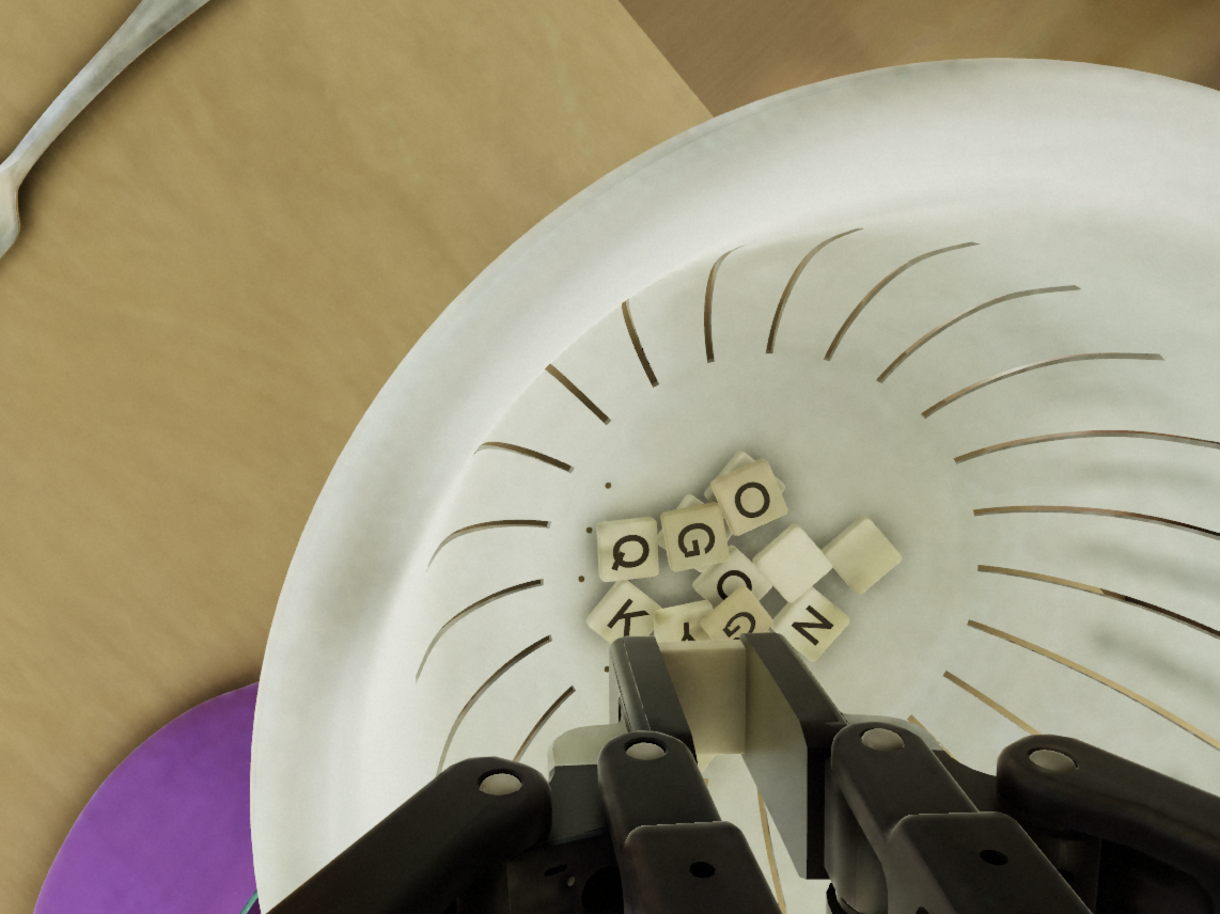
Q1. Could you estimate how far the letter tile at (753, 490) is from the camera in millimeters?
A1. 305 millimetres.

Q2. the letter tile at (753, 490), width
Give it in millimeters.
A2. 19 millimetres.

